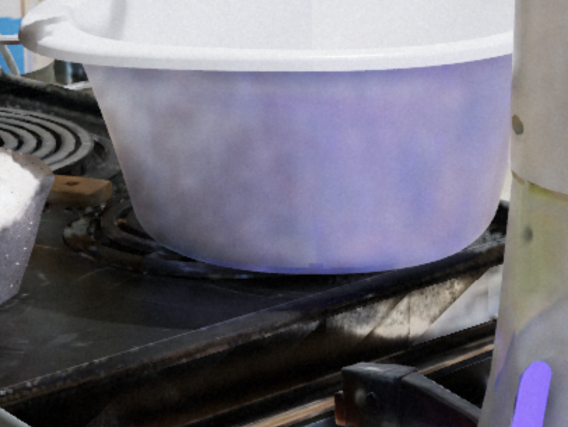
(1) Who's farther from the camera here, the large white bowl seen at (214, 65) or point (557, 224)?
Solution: The large white bowl seen at (214, 65)
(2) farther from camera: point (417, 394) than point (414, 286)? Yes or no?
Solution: No
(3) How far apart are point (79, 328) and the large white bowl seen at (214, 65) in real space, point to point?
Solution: About 15 centimeters
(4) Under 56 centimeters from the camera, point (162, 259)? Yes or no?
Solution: No
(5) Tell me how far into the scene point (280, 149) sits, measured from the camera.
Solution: About 126 centimeters
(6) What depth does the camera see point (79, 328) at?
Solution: About 128 centimeters
